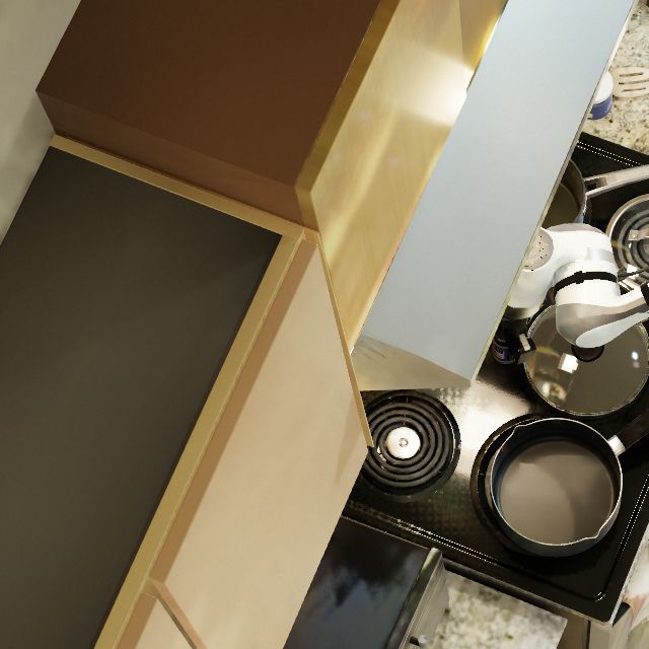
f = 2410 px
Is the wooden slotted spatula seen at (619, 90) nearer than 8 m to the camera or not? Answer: Yes
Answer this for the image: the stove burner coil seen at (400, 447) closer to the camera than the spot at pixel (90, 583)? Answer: No
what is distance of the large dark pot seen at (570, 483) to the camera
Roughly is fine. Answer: Around 3.8 m.
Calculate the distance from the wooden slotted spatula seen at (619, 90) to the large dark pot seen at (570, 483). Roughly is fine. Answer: About 0.7 m, straight-line.
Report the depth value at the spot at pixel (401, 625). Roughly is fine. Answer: About 3.6 m.
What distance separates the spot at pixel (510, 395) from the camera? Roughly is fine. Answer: Somewhere near 3.9 m.
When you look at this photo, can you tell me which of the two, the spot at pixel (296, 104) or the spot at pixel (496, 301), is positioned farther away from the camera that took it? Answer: The spot at pixel (496, 301) is farther.
